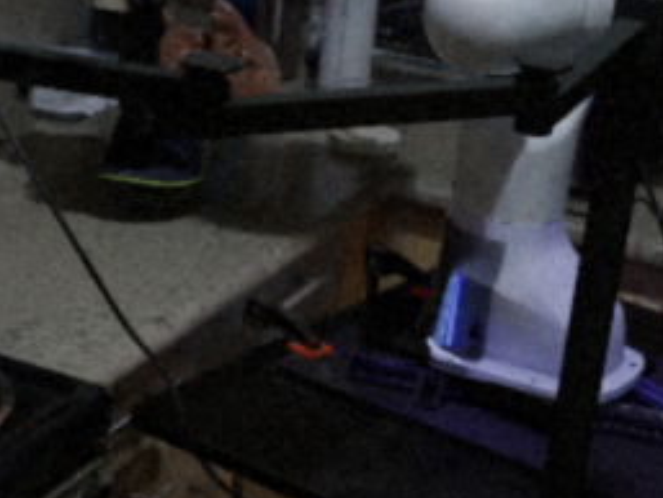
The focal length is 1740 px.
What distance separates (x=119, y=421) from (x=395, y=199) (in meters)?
0.660

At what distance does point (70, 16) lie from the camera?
2584 millimetres

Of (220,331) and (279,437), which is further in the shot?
(220,331)

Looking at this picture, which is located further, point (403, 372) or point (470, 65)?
point (403, 372)

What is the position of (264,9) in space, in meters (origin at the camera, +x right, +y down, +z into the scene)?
(-0.096, -0.345, 2.508)

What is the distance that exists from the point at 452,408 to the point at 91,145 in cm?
77.3

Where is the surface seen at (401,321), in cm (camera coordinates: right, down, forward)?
(7.2, 7.4, 178.4)

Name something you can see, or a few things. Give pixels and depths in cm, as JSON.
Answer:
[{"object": "white bottle", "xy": [354, 24], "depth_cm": 239.0}]

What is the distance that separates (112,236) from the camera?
6.327 feet

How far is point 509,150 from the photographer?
1.555m

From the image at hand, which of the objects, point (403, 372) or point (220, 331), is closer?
point (403, 372)

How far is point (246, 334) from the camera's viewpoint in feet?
6.471

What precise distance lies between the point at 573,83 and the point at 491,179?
456 millimetres

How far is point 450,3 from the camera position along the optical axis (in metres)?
1.464

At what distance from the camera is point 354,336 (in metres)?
1.737

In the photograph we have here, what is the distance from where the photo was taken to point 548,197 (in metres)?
1.578

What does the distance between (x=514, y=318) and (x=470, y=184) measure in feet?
0.425

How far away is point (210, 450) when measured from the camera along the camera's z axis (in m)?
1.522
